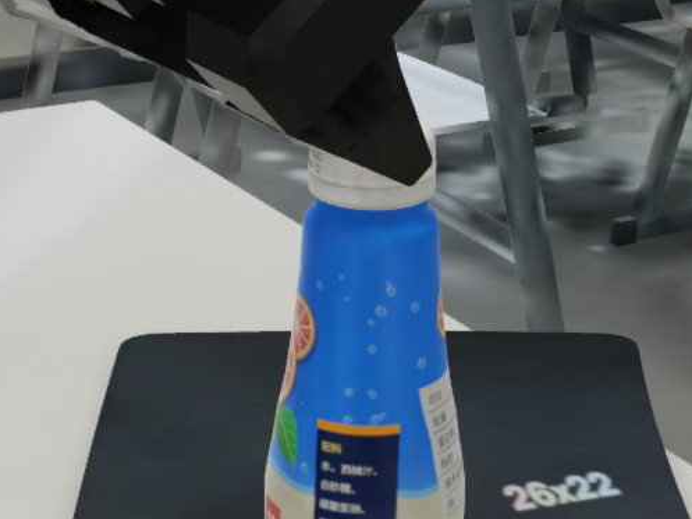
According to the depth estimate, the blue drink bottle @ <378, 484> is 604 mm from the camera.
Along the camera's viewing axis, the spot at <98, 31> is 582 mm out.
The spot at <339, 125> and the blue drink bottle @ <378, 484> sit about 142 mm from each other.
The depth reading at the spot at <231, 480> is 809 mm.
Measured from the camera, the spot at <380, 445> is 601 mm away.
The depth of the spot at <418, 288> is 594 mm.
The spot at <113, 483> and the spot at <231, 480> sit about 51 mm from each other.
